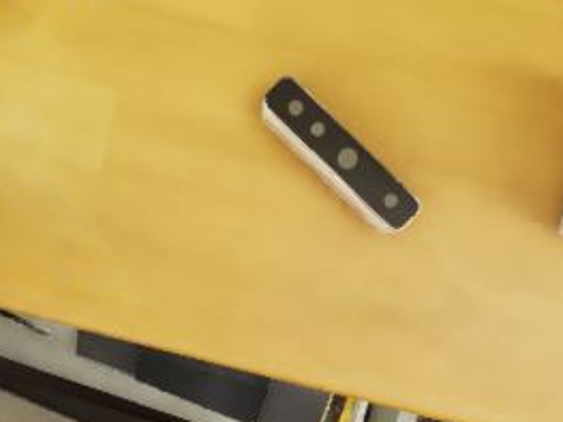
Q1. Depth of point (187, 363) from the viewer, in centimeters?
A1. 39.5

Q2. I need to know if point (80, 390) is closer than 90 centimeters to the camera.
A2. Yes.

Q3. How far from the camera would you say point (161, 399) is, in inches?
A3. 16.4

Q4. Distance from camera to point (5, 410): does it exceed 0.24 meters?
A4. Yes.

